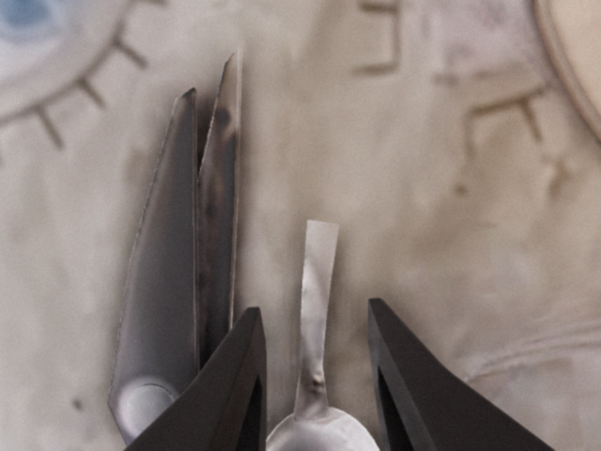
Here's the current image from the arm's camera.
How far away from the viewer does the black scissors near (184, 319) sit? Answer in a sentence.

I'd say 11.6 cm.

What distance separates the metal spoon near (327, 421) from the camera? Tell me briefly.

Depth: 12.0 cm.

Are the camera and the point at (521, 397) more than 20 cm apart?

No.

